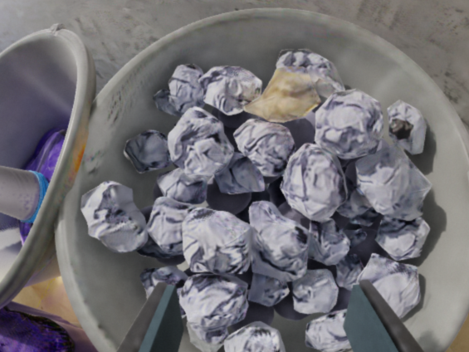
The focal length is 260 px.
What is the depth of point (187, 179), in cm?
18.1
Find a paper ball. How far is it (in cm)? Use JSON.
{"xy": [207, 251], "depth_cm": 13.7}
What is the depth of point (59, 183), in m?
0.14
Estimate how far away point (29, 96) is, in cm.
25.9
